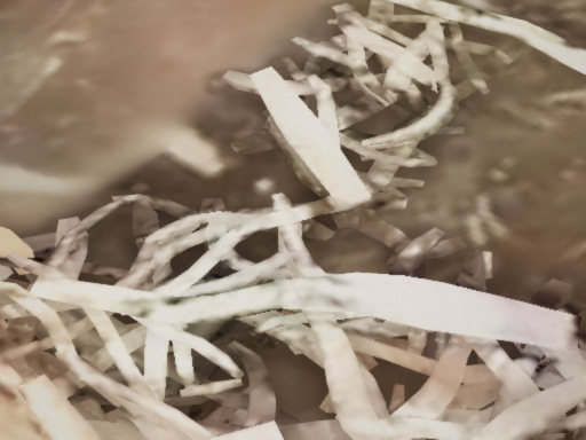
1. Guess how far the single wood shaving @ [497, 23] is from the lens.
Around 472 millimeters.
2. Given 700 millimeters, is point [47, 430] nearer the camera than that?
Yes.
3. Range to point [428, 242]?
Around 404 millimeters.
